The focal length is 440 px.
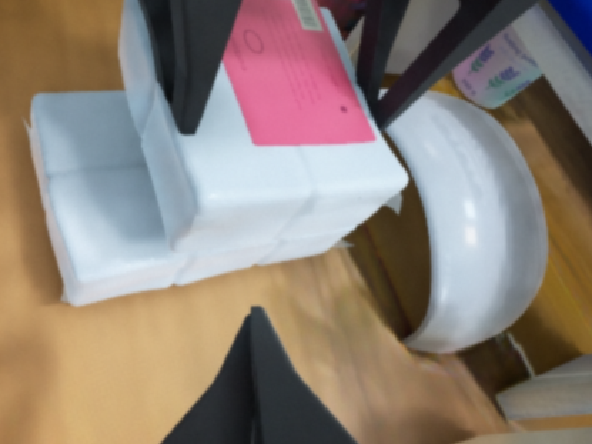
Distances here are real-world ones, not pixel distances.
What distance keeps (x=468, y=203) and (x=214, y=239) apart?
0.489 feet

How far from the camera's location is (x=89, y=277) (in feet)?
0.528

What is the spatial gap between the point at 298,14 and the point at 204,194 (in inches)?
4.34

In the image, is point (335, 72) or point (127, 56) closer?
point (127, 56)

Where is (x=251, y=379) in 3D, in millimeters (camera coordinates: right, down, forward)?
(-8, 28, 79)

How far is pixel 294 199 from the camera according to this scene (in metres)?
0.149

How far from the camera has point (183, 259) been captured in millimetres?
187

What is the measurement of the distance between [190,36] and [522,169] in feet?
0.786

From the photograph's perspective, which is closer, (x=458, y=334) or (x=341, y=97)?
(x=341, y=97)

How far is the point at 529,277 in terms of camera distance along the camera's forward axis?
0.271m

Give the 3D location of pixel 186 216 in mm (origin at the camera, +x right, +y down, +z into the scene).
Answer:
(-36, -2, 138)

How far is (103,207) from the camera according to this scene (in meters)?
0.175

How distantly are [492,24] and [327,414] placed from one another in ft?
0.469

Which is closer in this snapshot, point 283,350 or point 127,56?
point 283,350

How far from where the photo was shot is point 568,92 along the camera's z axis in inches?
9.49

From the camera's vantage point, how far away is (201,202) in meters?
0.129

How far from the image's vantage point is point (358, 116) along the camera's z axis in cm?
18.3
